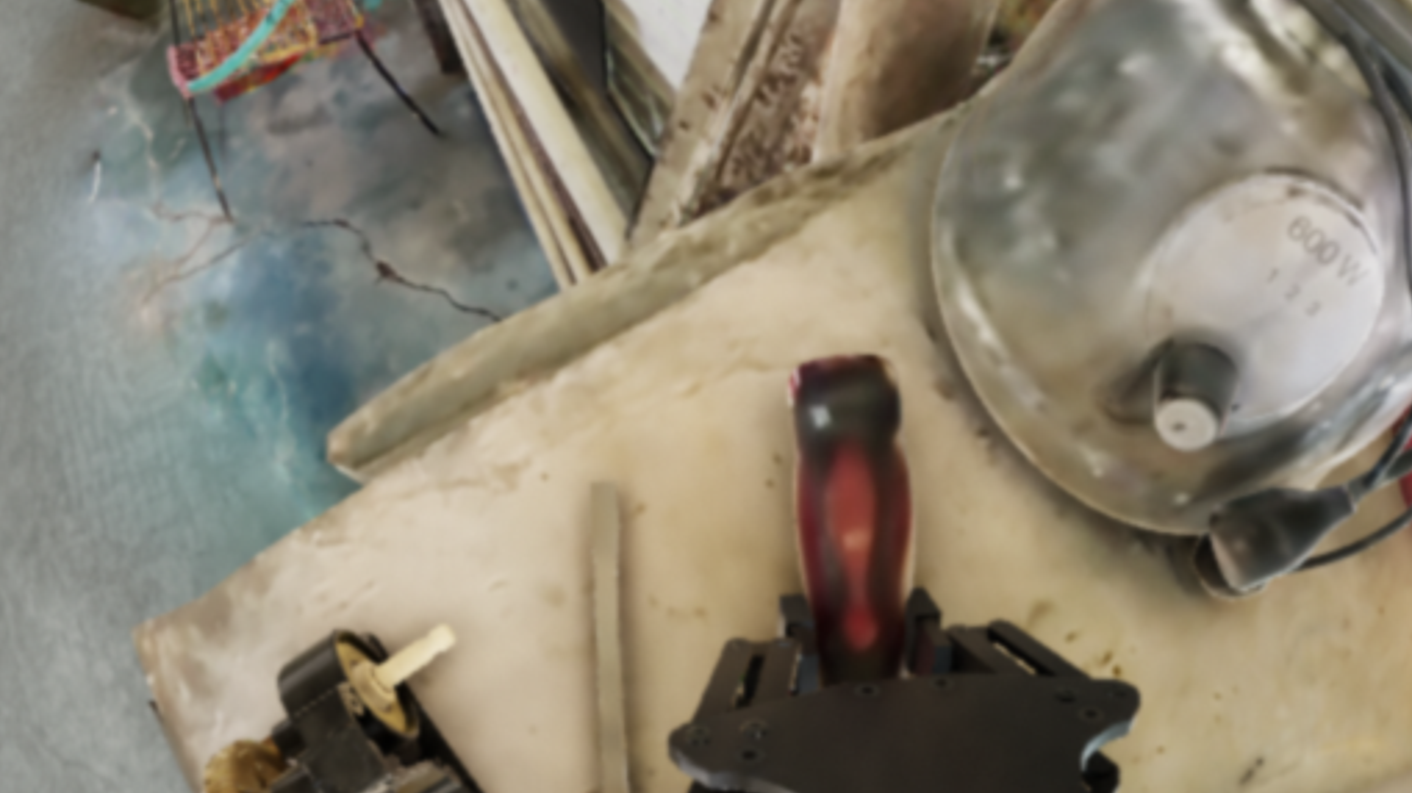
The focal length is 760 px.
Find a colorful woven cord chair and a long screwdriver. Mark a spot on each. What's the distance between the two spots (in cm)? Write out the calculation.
Colorful woven cord chair: pixel (267, 48), depth ≈ 120.7 cm
Long screwdriver: pixel (850, 539), depth ≈ 17.7 cm
Offset in the image plane ≈ 99.9 cm
Depth offset = 120.7 − 17.7 = 103.0 cm
Total distance = √(offset in the image plane² + depth offset²) = √(99.9² + 103.0²) = 143.5 cm
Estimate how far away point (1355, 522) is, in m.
0.206
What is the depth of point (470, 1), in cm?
100.8
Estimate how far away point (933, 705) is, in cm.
12.2
